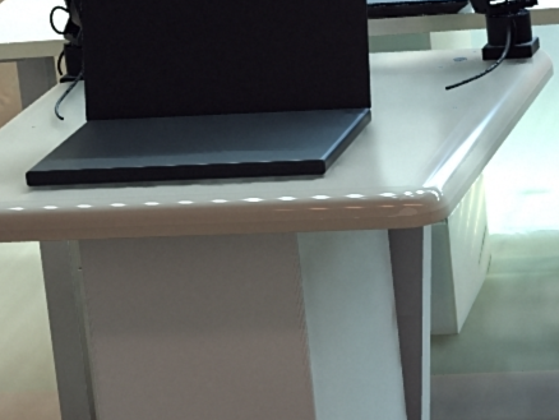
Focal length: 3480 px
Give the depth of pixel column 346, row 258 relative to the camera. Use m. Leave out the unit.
4.46

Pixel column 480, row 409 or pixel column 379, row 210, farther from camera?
pixel column 480, row 409

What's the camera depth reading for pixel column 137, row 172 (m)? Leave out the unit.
4.23

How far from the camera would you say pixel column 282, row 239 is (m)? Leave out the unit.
4.23

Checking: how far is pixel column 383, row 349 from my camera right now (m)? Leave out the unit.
4.64

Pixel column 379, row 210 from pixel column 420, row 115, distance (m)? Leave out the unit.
0.39

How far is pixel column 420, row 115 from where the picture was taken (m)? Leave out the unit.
4.42

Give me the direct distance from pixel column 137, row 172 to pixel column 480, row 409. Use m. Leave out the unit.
1.54

